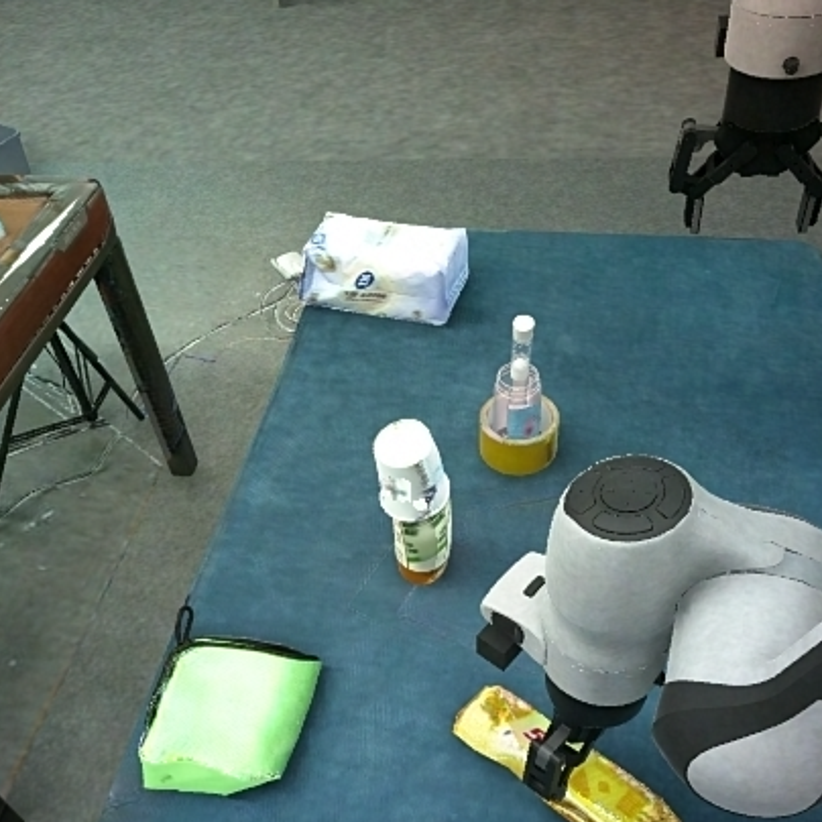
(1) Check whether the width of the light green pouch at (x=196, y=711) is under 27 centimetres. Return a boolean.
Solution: True
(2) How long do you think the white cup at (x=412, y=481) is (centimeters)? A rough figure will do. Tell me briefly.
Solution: That's around 10 centimetres.
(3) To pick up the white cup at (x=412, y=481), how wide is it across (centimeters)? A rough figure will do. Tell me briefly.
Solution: Close to 6 centimetres.
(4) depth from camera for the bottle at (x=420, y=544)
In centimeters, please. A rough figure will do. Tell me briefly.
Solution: It's roughly 93 centimetres from the lens.
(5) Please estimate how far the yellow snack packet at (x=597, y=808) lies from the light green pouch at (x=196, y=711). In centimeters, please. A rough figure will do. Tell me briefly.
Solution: That's roughly 38 centimetres.
